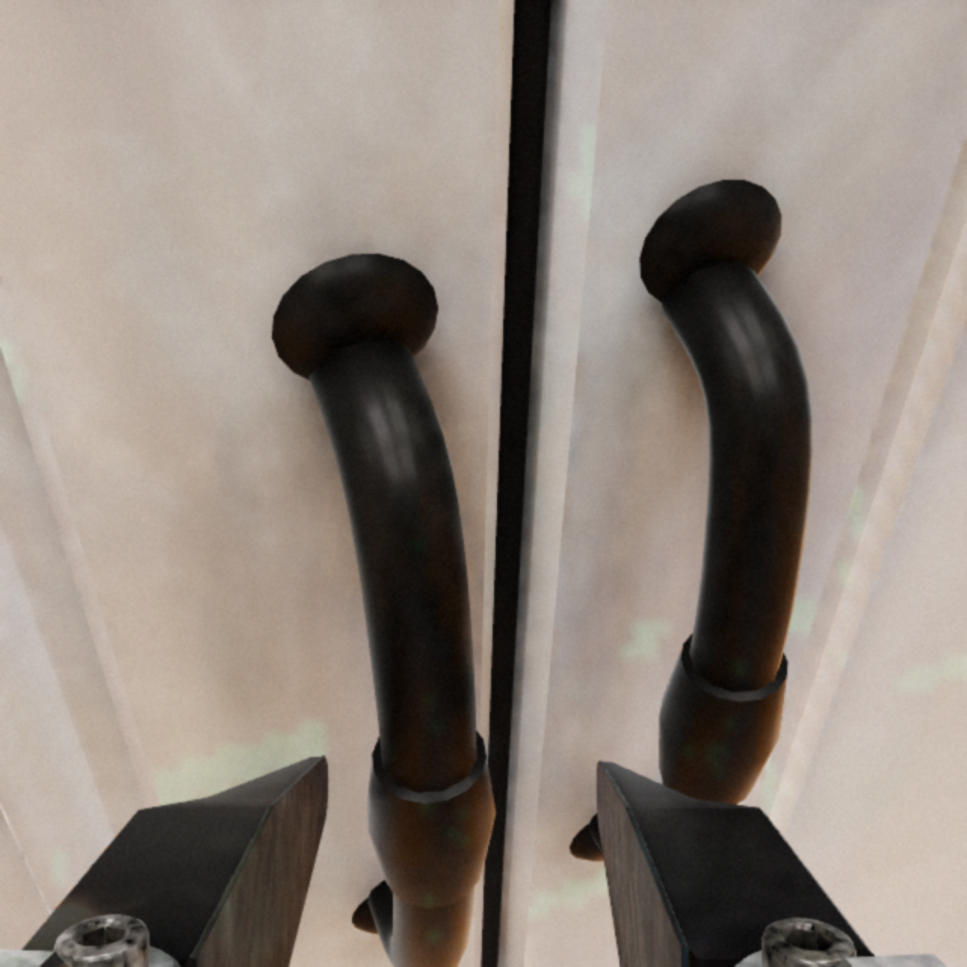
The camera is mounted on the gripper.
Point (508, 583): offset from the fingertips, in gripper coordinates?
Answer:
Right 0.2 inches; up 0.8 inches; forward 0.6 inches
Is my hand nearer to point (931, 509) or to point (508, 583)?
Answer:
Point (508, 583)
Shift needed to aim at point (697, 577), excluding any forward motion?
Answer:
Right 1.3 inches; up 0.8 inches
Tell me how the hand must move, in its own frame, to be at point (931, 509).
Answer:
Right 3.0 inches; up 1.1 inches; forward 2.0 inches
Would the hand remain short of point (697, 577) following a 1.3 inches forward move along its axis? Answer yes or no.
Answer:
No
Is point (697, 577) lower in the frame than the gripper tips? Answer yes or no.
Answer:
No
